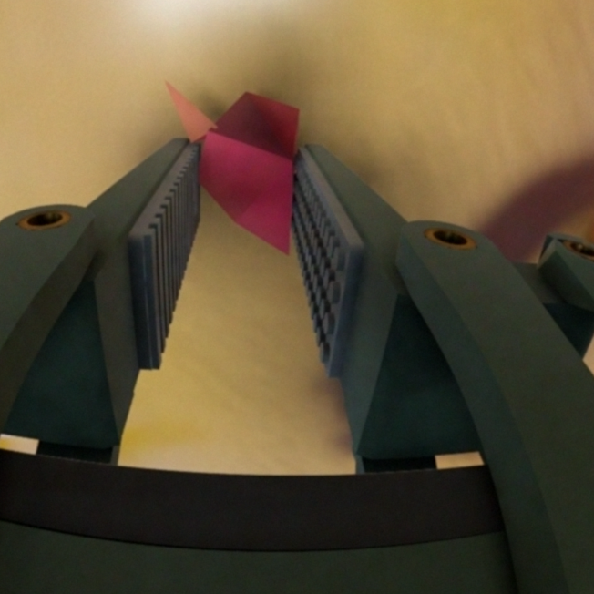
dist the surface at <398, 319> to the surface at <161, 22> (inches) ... 5.2
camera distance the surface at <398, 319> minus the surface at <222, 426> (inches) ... -7.8
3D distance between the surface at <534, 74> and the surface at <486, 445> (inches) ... 6.9
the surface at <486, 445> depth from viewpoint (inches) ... 1.0
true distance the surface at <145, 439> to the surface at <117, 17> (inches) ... 8.6
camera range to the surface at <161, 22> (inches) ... 5.0
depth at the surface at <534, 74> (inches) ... 5.8
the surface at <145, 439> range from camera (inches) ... 9.8
